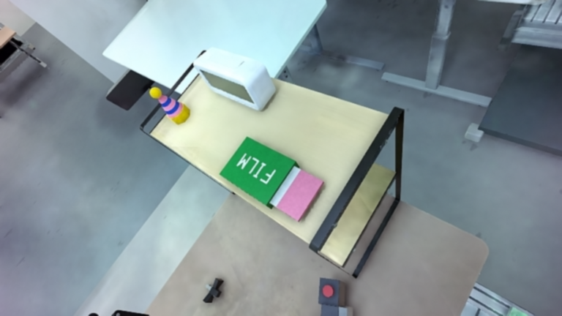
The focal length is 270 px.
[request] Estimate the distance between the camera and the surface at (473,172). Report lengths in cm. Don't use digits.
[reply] one hundred thirty-nine centimetres
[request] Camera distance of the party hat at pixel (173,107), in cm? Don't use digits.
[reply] forty-seven centimetres
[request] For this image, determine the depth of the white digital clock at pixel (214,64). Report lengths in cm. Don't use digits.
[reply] forty-two centimetres
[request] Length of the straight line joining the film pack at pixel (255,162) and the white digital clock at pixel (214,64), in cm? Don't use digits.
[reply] seventeen centimetres
